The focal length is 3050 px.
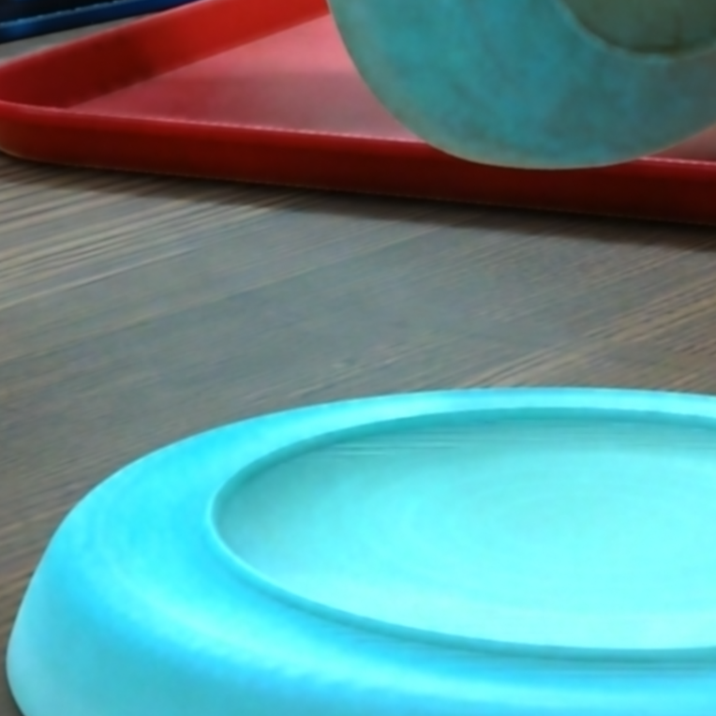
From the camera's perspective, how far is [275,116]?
912 mm

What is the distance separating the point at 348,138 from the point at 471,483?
12.36 inches

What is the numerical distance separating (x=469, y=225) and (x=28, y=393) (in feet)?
0.62

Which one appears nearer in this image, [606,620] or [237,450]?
[606,620]

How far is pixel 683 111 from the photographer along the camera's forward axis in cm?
60.4

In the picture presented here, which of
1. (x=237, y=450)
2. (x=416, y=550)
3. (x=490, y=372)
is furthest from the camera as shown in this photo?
(x=490, y=372)

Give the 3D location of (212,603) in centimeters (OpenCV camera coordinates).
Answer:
(-2.1, 3.5, 44.1)

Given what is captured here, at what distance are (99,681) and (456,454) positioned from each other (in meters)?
0.10

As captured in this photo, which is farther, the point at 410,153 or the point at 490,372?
the point at 410,153

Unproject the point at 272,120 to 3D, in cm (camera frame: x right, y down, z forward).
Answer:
(-2.5, -7.1, 90.6)

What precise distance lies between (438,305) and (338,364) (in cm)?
5.8

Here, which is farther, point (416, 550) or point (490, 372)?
point (490, 372)

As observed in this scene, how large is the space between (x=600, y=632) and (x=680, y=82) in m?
0.19

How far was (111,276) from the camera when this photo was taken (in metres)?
0.73

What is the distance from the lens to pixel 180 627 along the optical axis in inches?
17.00

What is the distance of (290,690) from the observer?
41.3 centimetres

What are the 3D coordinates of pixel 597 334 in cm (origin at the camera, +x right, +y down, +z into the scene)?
(5.3, -0.5, 68.0)

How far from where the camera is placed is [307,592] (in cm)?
44.7

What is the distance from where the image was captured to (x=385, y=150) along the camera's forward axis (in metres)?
0.80

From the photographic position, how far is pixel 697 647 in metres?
0.42

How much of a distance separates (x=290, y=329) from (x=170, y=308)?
3.3 centimetres

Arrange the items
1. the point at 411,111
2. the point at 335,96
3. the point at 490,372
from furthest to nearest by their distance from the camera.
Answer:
the point at 335,96 > the point at 490,372 > the point at 411,111

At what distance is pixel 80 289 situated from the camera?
28.17 inches
